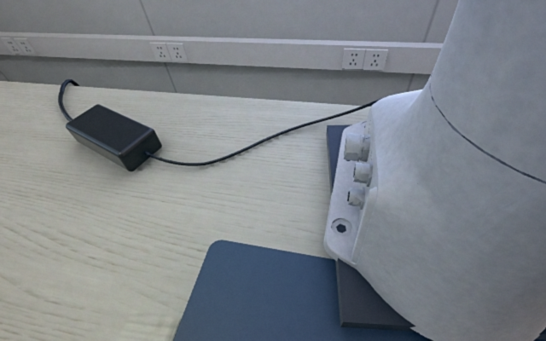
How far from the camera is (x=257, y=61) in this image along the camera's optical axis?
1287 mm

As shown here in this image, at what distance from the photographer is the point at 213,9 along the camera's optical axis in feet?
3.91

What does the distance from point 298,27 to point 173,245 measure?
1150mm

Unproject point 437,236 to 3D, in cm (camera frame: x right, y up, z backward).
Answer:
(8.3, -3.3, -14.1)

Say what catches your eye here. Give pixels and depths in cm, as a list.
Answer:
- power adapter [124, 143]: 30.5 cm

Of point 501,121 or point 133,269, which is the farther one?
point 133,269

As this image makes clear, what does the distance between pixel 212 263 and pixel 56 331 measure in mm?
125

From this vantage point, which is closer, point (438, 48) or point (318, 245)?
point (318, 245)

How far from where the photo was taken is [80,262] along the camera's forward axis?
252mm

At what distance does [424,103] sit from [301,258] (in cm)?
15.6

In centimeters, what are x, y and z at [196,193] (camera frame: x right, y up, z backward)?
(-8.0, -2.4, -29.2)

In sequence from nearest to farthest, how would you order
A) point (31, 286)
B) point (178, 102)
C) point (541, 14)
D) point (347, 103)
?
point (541, 14), point (31, 286), point (178, 102), point (347, 103)

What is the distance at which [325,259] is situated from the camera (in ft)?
0.77

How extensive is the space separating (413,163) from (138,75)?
170.9 centimetres

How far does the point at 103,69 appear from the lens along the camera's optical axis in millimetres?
1574

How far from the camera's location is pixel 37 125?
1.281ft

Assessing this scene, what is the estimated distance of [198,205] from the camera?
28.3 cm

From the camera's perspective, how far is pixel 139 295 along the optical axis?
22.9 centimetres
